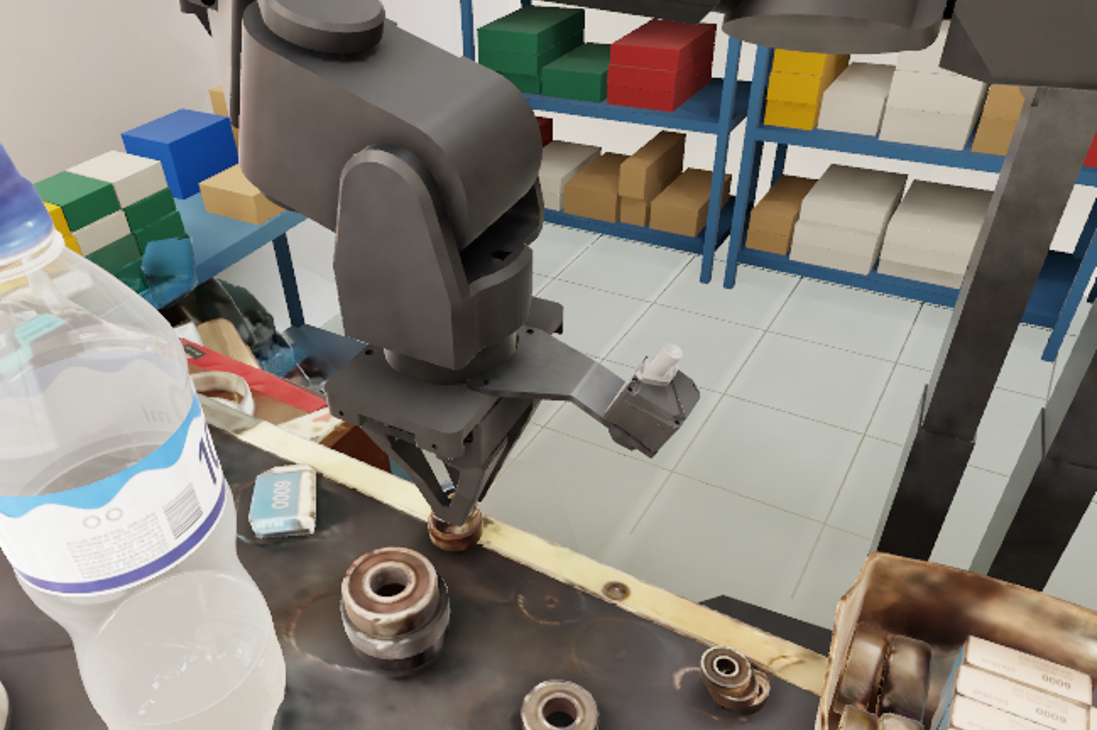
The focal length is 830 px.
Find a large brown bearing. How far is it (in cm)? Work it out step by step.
Location: (398, 607)
Edges: (343, 601), (437, 582)
Apparent size = √((437 - 343)² + (601 - 582)²) = 96 px
Actual size ≈ 4.6 cm
Depth = focal length × actual size / apparent size = 830 × 4.6 / 96 = 39.8 cm
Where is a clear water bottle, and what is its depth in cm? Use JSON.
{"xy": [156, 517], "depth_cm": 28.0}
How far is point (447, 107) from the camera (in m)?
0.28
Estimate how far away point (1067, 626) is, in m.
0.33
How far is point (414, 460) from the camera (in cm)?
39.2
